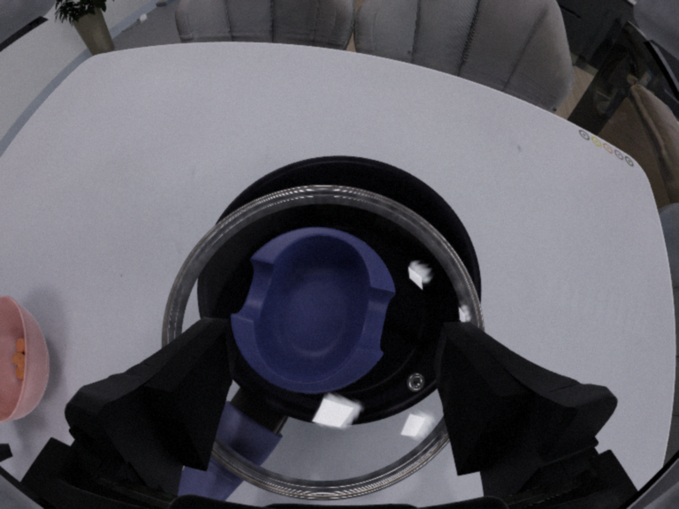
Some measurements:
Based on this photo, what's the distance between the surface at (226, 11) and the surface at (505, 55)? In millimetres, please.
Roughly 702 mm.

Based on this photo, what's the distance between the surface at (511, 20) and the surface at (676, 294)? In millimetres, please.
Roughly 644 mm.

Based on this photo, what's the distance between the surface at (524, 81) and the surface at (278, 378)? In millimetres, please.
Roughly 719 mm.

From the camera, how far is the surface at (676, 294)? In millimetres, please.
About 320 mm.

Does the camera see the surface at (524, 81) from a shorter distance than the surface at (182, 390)? Write 1 for yes and 0 for no.
0

Looking at this photo, what's the depth of the surface at (278, 378)? In millimetres, please.
92 mm or so.

